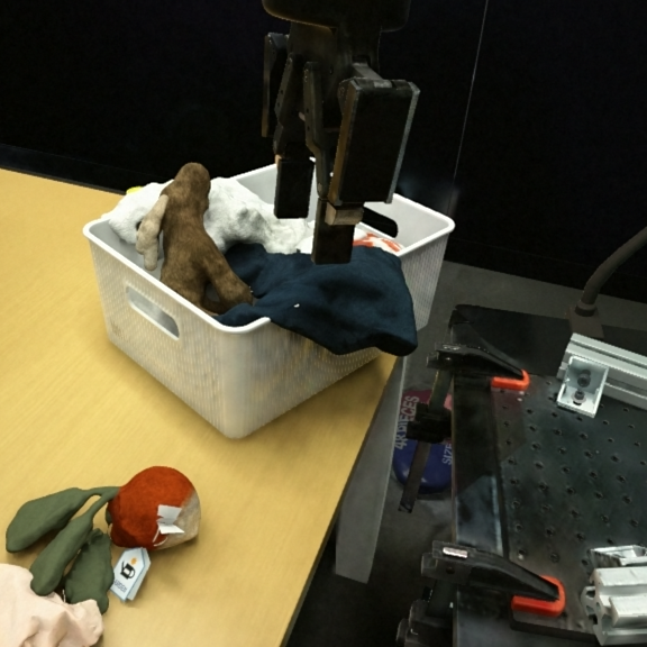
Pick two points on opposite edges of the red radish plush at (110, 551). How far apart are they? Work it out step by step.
Actual size ≈ 10.4 cm
Endpoints: (91, 488), (125, 598)
Size in pixels = √((125 − 91)² + (598 − 488)²) = 115 px
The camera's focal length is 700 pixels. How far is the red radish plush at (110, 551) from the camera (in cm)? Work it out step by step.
Distance from the camera = focal length × actual size ÷ size in pixels = 700 × 10.4 ÷ 115 = 63.3 cm
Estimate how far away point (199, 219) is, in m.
0.833
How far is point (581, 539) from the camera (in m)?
0.592
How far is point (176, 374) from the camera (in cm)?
80.8
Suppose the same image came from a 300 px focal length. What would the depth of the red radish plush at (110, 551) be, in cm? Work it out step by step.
Distance from the camera = focal length × actual size ÷ size in pixels = 300 × 10.4 ÷ 115 = 27.1 cm
